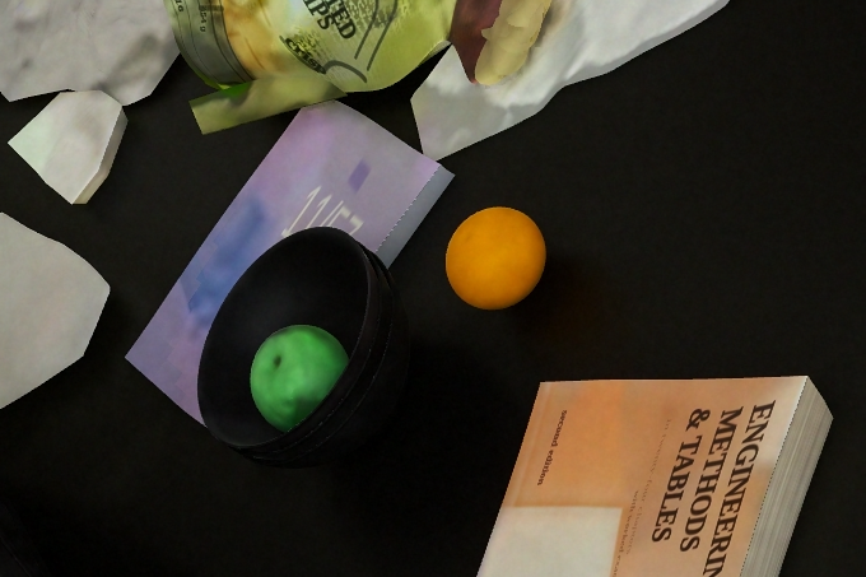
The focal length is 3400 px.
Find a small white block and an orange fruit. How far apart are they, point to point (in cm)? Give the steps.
Small white block: pixel (69, 143), depth: about 298.6 cm
Orange fruit: pixel (488, 266), depth: about 242.2 cm
Difference across the image: about 38.8 cm
Depth difference = 298.6 - 242.2 = 56.4 cm
Total distance = sqrt(difference across the image^2 + depth difference^2) = sqrt(38.8^2 + 56.4^2) = 68.5 cm
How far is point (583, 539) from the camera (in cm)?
223.9
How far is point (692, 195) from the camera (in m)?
2.394
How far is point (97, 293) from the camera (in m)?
2.834
